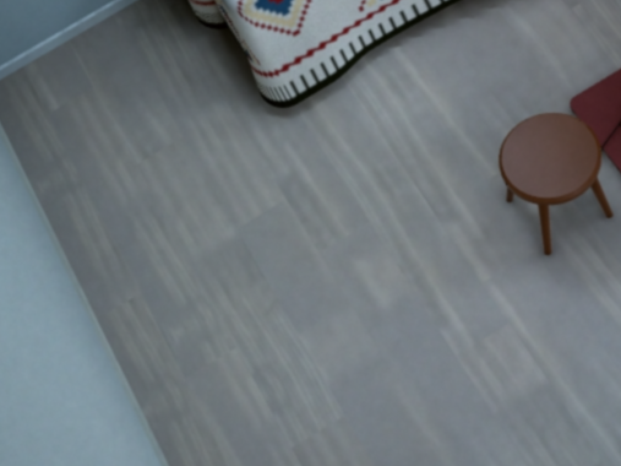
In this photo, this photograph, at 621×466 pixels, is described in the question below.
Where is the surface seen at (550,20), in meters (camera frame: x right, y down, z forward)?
(0.813, -0.719, 4.611)

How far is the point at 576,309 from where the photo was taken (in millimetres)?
4147

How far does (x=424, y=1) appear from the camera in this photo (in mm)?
4615

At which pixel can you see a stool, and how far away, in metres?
[535, 174], 3.992 metres

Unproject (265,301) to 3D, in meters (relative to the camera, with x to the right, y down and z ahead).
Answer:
(-0.147, 0.220, 4.417)

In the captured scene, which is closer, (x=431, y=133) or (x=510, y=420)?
(x=510, y=420)

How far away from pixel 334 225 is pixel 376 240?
0.512 ft

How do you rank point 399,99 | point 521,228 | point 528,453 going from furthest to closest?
point 399,99
point 521,228
point 528,453

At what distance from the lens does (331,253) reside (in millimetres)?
4434

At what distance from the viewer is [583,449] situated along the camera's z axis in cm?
395.9

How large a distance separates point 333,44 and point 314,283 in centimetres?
81.8

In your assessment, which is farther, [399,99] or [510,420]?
[399,99]

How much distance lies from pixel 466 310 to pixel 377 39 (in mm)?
1028

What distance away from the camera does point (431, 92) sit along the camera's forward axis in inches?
181.19

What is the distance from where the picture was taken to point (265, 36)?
14.636ft

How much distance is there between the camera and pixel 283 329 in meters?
4.358

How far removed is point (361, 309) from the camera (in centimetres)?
432.1

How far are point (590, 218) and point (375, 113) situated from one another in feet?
2.726
